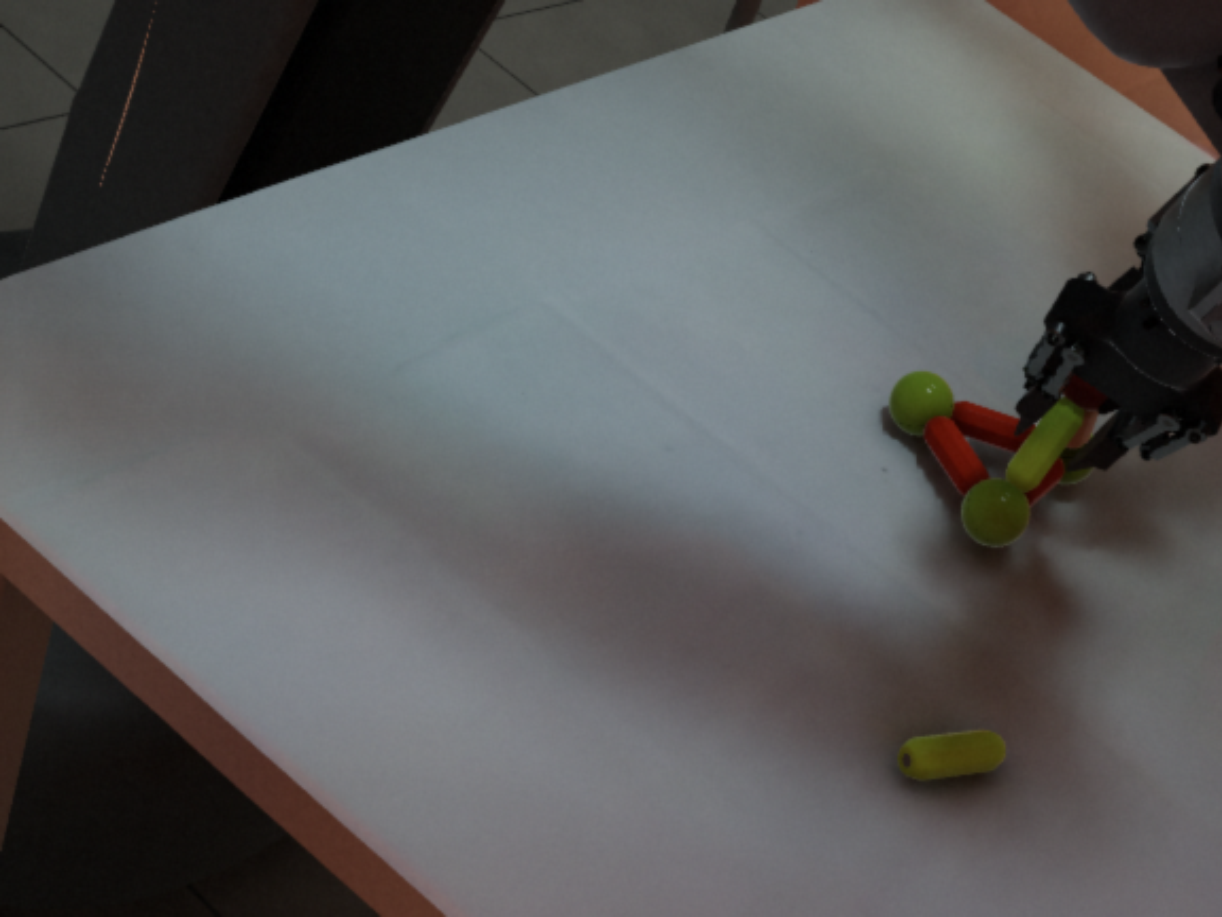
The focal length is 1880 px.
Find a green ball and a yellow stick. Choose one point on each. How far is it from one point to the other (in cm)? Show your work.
Green ball: pixel (987, 525), depth ≈ 93.5 cm
Yellow stick: pixel (1044, 444), depth ≈ 93.6 cm
Difference in the image plane ≈ 4.9 cm
Depth difference = 93.6 - 93.5 = 0.1 cm
Total distance = sqrt(difference in the image plane^2 + depth difference^2) = sqrt(4.9^2 + 0.1^2) = 4.9 cm
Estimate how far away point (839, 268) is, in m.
1.10
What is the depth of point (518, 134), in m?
1.07
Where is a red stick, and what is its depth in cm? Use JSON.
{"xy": [966, 474], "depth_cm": 95.7}
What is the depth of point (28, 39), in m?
2.23
